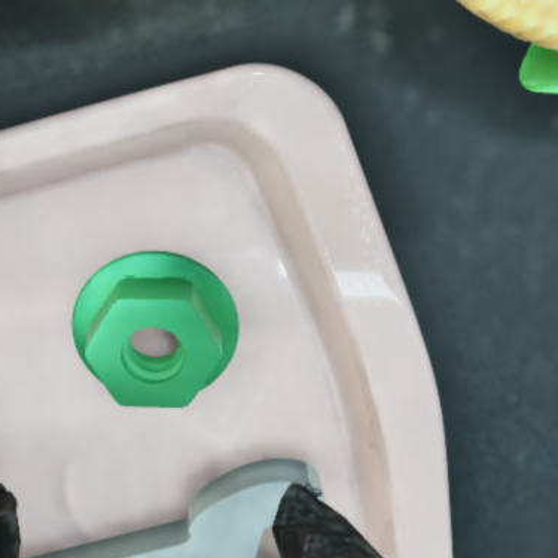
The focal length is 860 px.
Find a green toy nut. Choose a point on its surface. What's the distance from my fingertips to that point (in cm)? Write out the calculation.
Where the fingertips would meet: pixel (146, 497), depth ≈ 13.9 cm
Green toy nut: pixel (109, 351), depth ≈ 16.6 cm
Ahead = object depth − fingertip depth = 16.6 − 13.9 = 2.7 cm
Right of the fingertips ≈ -0.9 cm
Down from the fingertips ≈ -2.4 cm
Distance = √(ahead² + right² + down²) = √(2.7² + (-0.9)² + (-2.4)²) = 3.7 cm
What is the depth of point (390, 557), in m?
0.198
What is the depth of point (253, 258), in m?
0.172
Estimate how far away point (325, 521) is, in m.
0.125
